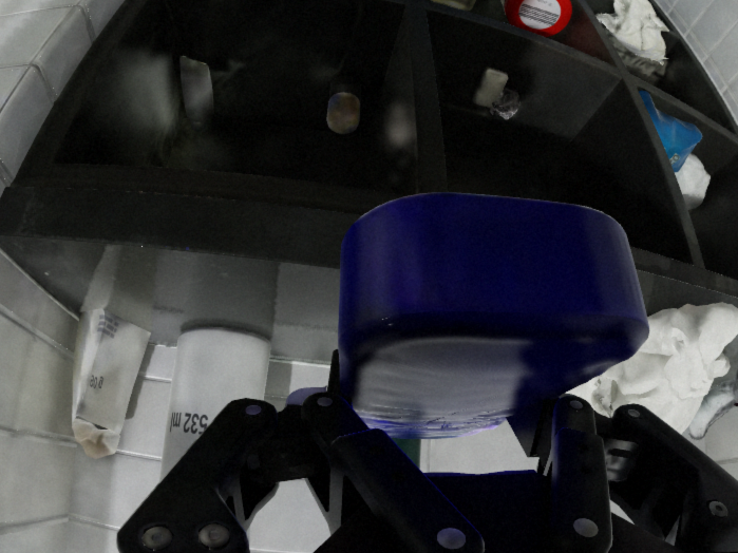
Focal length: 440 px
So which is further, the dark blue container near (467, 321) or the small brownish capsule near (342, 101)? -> The small brownish capsule.
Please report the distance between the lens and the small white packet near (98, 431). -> 30.4 cm.
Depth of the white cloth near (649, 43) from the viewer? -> 52.8 cm.
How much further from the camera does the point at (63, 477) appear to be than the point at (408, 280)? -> 22.1 cm.
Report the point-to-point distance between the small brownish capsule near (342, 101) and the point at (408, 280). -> 39.7 cm.
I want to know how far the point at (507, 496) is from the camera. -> 8.1 cm.
